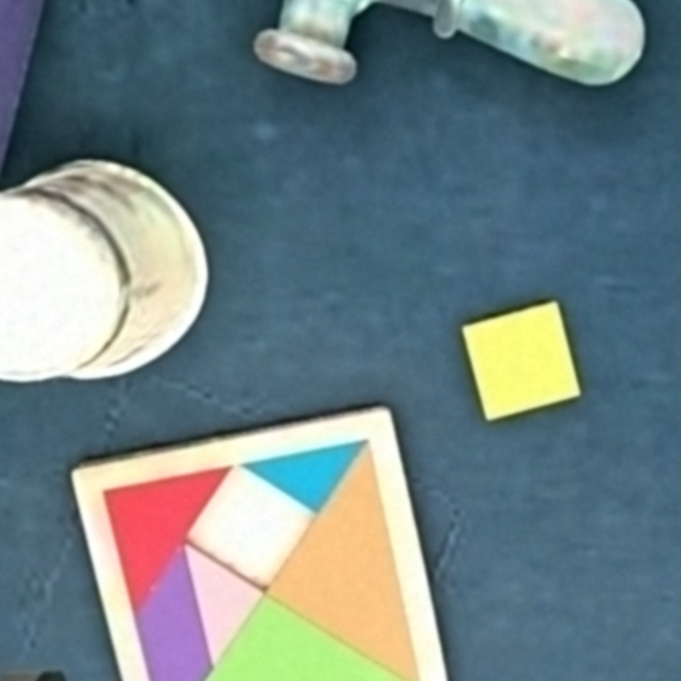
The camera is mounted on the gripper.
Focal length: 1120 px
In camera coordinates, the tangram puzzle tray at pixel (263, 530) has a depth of 42.6 centimetres.
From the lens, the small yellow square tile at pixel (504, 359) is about 40.9 centimetres away.
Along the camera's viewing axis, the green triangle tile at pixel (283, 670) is 42.5 centimetres out.
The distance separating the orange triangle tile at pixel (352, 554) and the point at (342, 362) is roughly 7.2 centimetres.
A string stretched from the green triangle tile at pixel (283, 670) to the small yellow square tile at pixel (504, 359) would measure 14.5 centimetres.
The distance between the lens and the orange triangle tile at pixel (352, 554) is 41.8 centimetres.
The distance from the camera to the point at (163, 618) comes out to 42.5 centimetres.
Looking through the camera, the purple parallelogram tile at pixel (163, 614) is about 42.5 centimetres away.
